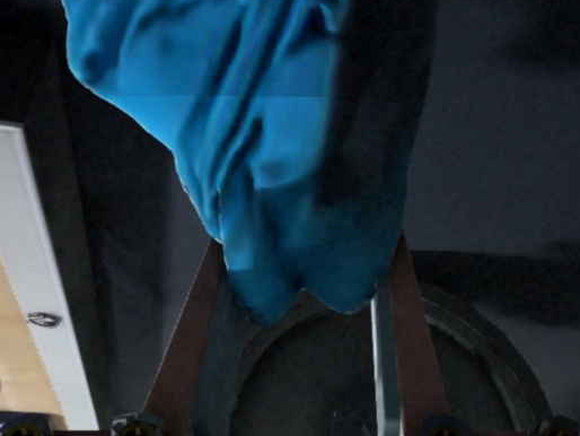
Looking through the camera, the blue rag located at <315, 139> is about 140 millimeters away.
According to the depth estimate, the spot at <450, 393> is 283 millimeters from the camera.
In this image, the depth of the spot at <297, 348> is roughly 294 millimeters.
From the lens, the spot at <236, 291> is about 140 millimeters away.
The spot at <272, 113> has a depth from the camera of 140 millimeters.
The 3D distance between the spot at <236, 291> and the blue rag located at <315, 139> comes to 38 millimeters.
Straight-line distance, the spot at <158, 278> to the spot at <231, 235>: 226 millimeters.
